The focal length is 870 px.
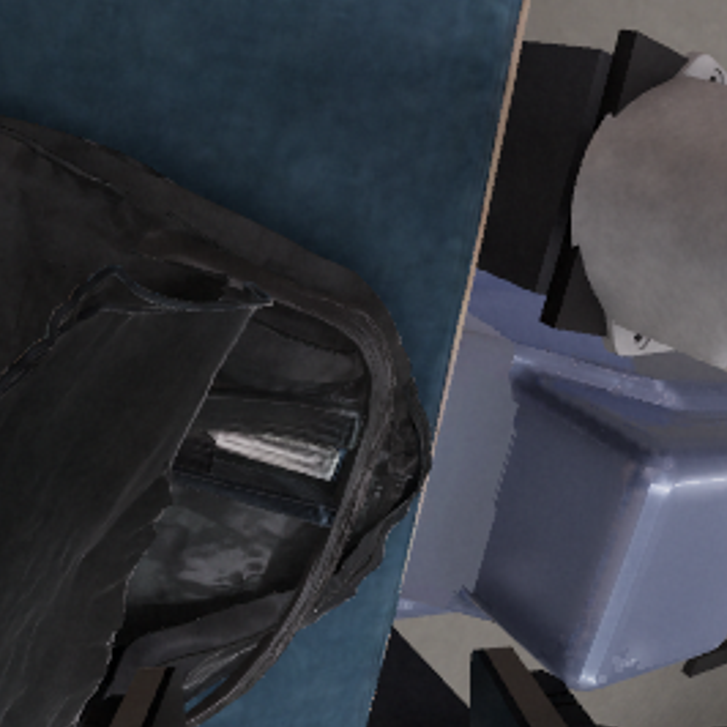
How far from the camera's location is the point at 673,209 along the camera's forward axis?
0.410 meters

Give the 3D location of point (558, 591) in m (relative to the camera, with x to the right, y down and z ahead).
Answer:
(0.146, 0.166, 0.619)

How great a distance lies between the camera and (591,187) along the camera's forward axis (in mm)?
445

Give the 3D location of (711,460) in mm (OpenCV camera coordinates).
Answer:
(250, 64, 589)

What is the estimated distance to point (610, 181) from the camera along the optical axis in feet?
1.434

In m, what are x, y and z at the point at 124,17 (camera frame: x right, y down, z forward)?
(-0.090, -0.137, 0.314)

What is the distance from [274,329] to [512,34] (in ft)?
0.627

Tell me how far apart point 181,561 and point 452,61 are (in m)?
0.270

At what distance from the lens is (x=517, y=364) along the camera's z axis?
2.227ft

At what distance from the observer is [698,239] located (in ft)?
1.315

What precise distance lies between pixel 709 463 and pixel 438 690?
0.990 feet

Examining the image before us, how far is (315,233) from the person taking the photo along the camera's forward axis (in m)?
0.391

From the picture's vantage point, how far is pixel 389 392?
397mm

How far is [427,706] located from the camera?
67.8 centimetres

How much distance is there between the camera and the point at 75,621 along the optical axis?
23.3cm

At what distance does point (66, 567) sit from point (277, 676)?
0.943 ft

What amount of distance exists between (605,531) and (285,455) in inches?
11.62
